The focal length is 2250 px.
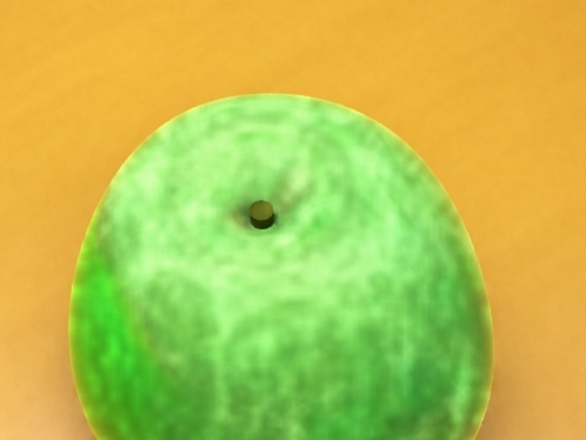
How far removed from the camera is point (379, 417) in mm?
363

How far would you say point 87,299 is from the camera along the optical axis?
0.38 meters

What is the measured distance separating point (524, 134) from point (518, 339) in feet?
0.17

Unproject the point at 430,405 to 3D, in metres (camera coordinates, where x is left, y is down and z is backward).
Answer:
(-0.022, 0.030, -0.368)

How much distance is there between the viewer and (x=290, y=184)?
1.227ft

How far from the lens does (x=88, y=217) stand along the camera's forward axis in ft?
1.50

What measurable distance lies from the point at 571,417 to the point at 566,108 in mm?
78

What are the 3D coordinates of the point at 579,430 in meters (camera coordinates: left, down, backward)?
(-0.053, 0.039, -0.418)

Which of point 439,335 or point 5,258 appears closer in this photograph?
point 439,335

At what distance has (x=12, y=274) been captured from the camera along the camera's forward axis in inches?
17.63

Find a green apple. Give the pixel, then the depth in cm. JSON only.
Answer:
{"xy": [300, 257], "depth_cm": 35.9}

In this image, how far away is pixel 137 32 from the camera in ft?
1.61

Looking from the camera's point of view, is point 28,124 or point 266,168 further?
point 28,124

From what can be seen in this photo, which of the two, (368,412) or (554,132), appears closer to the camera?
(368,412)

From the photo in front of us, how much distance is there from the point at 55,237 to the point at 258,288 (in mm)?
105

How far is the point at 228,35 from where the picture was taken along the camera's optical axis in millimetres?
488

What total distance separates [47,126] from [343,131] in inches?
4.50

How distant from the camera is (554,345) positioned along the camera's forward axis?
430 mm
